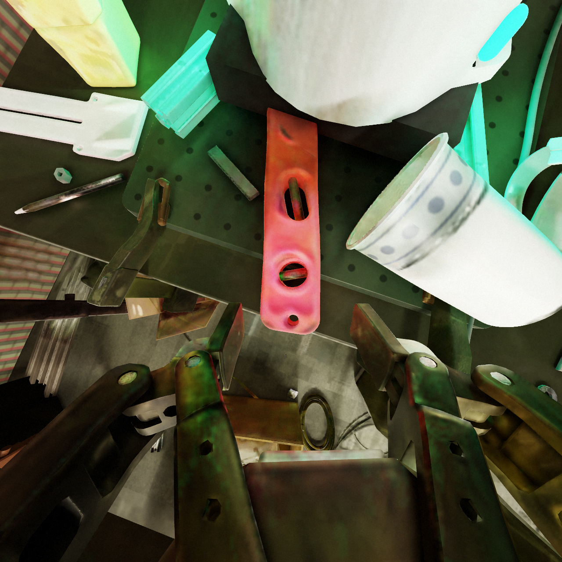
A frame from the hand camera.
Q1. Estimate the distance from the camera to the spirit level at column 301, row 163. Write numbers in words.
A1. fourteen centimetres

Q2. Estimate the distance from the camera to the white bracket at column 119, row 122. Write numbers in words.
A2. seventeen centimetres

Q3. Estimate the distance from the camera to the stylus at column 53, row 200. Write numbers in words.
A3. sixteen centimetres

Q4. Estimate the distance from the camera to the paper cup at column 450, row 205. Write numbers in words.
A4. nine centimetres

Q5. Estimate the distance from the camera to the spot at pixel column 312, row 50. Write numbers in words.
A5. ten centimetres

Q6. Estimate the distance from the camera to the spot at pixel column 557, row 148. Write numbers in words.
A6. fifteen centimetres

